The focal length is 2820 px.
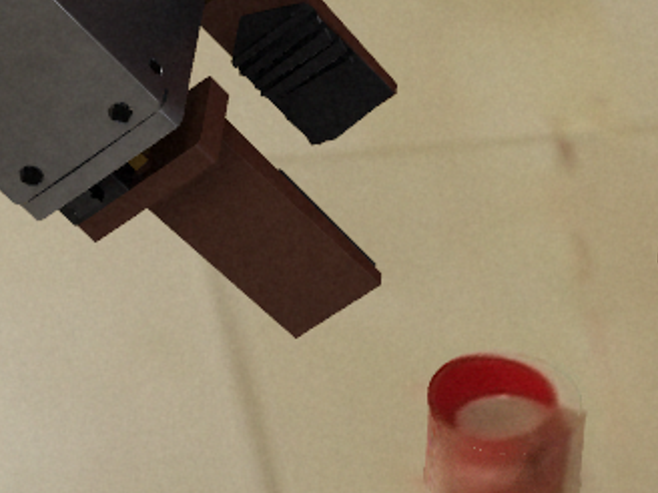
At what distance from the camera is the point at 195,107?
2.053 feet

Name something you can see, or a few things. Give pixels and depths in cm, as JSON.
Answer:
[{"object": "red cylinder", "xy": [532, 415], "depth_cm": 162.2}]

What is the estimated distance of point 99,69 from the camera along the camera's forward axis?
1.950 feet

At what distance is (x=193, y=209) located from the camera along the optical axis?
2.117ft

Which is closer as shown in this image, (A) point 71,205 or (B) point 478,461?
(A) point 71,205

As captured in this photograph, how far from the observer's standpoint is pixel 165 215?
0.647 metres

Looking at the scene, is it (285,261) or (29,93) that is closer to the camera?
(29,93)

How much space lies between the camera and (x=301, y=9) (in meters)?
0.708

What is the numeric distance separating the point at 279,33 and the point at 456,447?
0.917 metres

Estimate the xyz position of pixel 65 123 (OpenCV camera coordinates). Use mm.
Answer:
(-56, -26, 603)

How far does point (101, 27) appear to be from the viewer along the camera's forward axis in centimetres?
59.5

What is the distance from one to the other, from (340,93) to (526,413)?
917 millimetres

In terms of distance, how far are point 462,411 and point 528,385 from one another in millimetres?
47

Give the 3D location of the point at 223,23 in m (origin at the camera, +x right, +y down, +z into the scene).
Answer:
(-0.027, -0.057, 0.716)

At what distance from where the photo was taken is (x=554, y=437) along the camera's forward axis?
1602 mm

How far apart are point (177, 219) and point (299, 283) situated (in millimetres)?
34

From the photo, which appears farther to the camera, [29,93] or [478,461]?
[478,461]

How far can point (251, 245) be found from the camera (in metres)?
0.652
